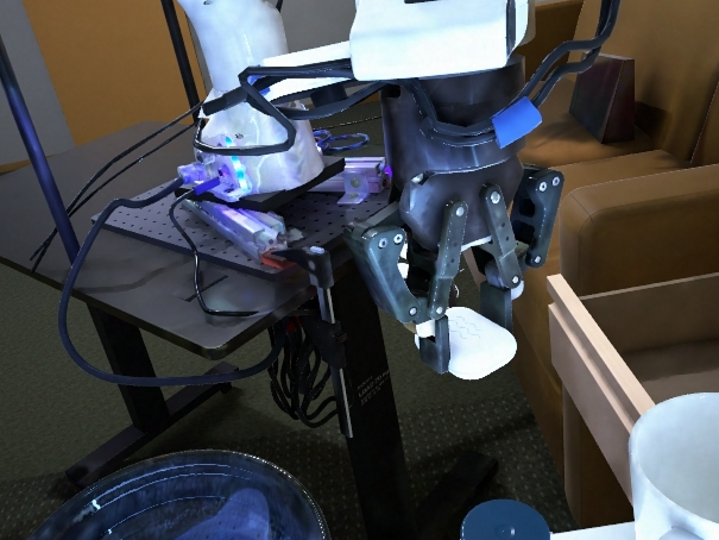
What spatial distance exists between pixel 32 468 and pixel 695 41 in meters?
1.945

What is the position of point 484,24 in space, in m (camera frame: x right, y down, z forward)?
(0.048, -0.095, 0.273)

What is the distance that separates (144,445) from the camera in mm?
1716

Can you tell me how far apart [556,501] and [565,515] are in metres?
0.038

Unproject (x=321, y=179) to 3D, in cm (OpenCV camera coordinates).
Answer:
(-5.4, -12.9, 99.1)

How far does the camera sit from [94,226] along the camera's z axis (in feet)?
3.001

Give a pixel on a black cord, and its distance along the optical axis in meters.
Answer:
(188, 239), 0.916 meters

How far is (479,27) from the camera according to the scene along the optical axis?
27.3cm

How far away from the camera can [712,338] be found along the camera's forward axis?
926 mm

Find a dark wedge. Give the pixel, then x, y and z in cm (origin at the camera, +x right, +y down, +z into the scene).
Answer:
(595,110), at (62.2, -42.2, 188.5)

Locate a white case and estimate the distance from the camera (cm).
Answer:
(472, 352), 40.8 cm

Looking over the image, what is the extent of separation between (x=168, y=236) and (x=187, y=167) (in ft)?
0.364

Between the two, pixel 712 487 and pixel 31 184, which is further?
pixel 31 184

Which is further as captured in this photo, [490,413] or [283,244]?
[490,413]

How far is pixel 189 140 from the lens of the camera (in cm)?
150.5

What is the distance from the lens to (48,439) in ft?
6.160

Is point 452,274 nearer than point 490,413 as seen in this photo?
Yes

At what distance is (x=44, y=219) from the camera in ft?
3.939

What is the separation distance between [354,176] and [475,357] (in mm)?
642

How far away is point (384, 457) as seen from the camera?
113.8 cm
